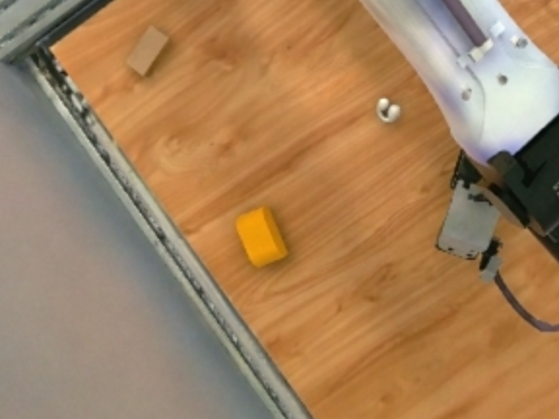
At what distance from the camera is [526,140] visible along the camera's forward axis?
27.2 cm

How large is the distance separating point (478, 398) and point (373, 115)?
355 mm

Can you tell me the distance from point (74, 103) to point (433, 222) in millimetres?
460

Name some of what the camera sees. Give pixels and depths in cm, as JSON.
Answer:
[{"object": "light brown flat block", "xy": [150, 53], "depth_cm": 64.6}, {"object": "yellow toy brick", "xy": [257, 243], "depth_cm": 60.5}]

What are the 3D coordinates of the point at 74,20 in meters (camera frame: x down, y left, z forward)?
(-0.215, 0.224, 0.692)

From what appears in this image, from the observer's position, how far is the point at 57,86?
29.35 inches

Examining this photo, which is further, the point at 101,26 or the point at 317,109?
the point at 101,26

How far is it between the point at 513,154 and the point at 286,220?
0.386m

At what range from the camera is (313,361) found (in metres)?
0.646

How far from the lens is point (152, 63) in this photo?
64.7 cm

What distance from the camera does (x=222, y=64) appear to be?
25.33 inches

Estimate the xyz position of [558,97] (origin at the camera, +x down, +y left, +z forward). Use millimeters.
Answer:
(-59, -146, 265)

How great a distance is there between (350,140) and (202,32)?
8.00 inches

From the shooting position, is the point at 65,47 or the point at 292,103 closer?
the point at 292,103

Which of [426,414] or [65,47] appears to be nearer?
[426,414]

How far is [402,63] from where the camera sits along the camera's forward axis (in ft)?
1.969

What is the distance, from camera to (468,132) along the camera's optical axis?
0.279 meters

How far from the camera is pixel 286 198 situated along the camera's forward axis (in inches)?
25.16
